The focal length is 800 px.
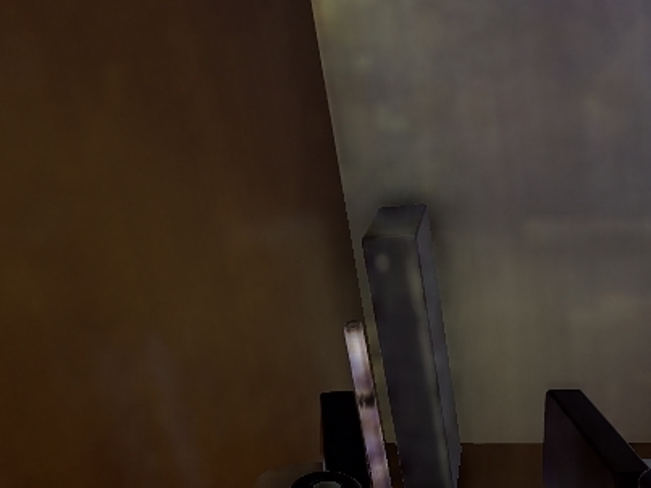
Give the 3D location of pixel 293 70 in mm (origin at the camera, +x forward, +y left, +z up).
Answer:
(299, 12, 65)

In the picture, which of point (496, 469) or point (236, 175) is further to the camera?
point (496, 469)

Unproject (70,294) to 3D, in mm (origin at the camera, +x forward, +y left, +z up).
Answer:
(154, 49, -10)

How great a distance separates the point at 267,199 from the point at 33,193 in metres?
0.123

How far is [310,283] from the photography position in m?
0.302

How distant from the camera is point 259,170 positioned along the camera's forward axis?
0.257 metres

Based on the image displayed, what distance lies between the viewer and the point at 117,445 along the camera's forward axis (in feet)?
0.545

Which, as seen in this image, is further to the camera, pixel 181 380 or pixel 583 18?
pixel 583 18

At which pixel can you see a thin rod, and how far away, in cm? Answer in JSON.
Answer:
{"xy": [367, 406], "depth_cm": 22.7}

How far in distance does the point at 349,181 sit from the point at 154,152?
0.172 meters

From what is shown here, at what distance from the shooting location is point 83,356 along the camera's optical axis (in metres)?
0.156

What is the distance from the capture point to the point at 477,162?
1.108 ft

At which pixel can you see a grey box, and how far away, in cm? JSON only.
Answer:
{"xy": [430, 378], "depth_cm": 33.0}

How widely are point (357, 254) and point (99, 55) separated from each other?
0.695ft

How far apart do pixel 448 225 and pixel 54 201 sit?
22.6 centimetres

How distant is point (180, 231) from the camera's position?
20.0cm

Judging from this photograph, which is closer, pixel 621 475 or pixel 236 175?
pixel 621 475

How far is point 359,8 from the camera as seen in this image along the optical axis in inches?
12.81

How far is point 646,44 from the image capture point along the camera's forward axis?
12.04 inches
